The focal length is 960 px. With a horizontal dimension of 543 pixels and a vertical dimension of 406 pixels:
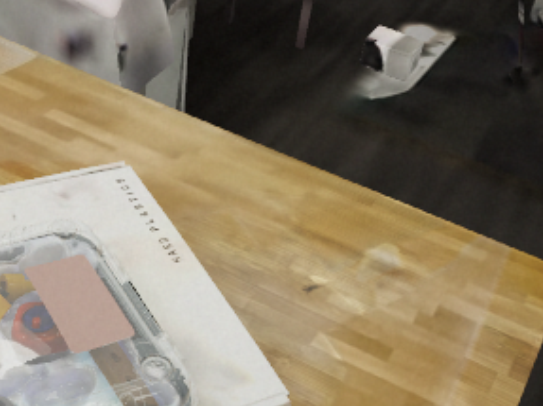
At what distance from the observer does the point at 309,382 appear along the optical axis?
1.130m

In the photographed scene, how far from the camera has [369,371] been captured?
3.799 feet

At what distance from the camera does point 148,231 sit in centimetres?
112.7

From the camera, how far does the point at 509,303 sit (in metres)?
1.290

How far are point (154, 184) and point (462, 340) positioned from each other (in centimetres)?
48.0

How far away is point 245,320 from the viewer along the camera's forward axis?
3.910ft

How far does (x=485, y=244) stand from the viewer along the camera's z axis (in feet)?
4.527

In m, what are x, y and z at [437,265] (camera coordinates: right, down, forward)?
(0.228, 0.085, 1.328)

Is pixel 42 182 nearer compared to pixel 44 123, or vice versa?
pixel 42 182

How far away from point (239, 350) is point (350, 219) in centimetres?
42.0

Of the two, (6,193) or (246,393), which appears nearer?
(246,393)

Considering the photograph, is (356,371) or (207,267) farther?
(207,267)

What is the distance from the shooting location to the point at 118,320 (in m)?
0.899

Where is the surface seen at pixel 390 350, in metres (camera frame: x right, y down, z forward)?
(0.146, 0.180, 1.190)

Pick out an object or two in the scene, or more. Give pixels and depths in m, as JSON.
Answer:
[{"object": "clear tool case", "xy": [25, 359], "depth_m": 0.845}]

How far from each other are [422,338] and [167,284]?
1.142ft

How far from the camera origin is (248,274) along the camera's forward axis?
1.256 meters

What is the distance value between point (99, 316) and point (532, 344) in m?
0.600
